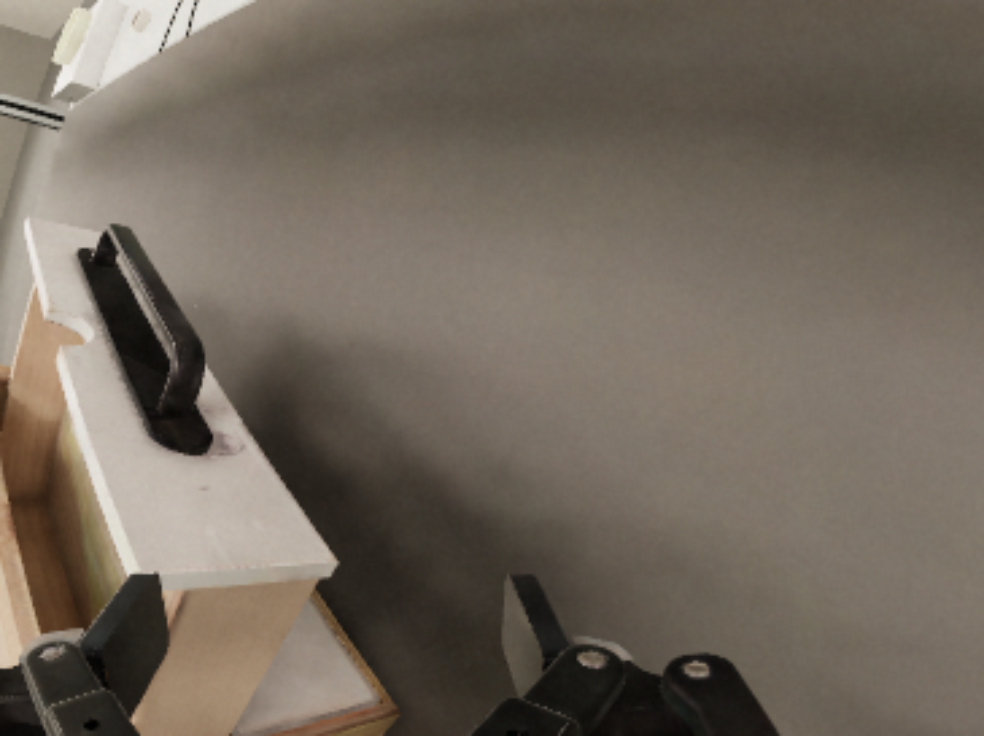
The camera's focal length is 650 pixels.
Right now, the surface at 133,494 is 3.8 inches from the gripper tips.
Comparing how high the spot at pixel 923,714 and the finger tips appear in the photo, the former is lower.
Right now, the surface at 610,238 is 8.8 inches from the gripper tips.
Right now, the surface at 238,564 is 2.5 inches from the gripper tips.
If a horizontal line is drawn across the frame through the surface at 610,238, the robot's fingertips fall below it.
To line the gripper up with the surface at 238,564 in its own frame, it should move 1.5 inches left and 0.6 inches down.
